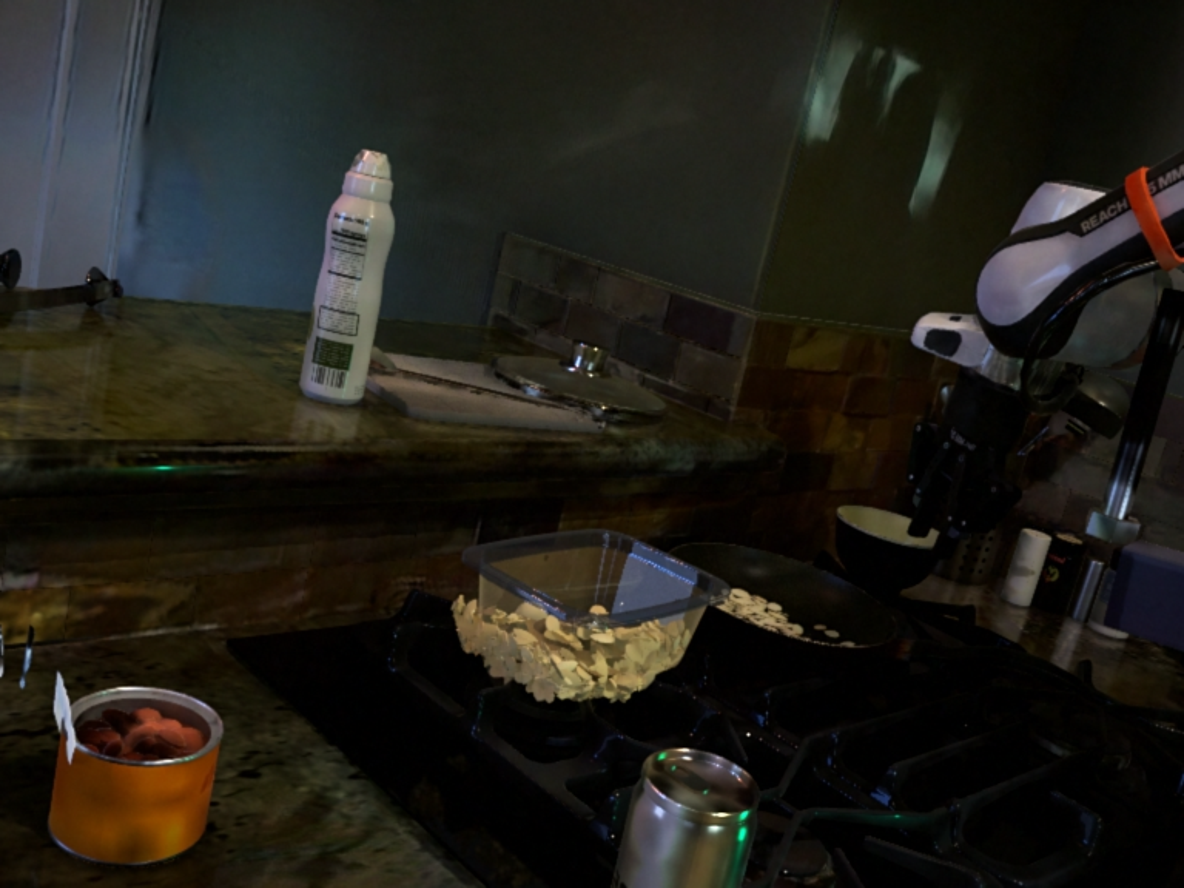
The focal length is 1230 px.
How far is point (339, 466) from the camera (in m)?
0.893
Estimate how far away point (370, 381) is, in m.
1.080
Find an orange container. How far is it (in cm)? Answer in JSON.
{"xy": [164, 807], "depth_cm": 64.6}
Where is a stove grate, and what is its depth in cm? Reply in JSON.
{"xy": [1007, 743], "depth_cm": 98.9}
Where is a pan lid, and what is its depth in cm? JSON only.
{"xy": [575, 381], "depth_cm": 119.4}
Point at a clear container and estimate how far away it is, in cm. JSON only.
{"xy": [515, 581], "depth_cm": 82.8}
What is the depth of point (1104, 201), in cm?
87.8
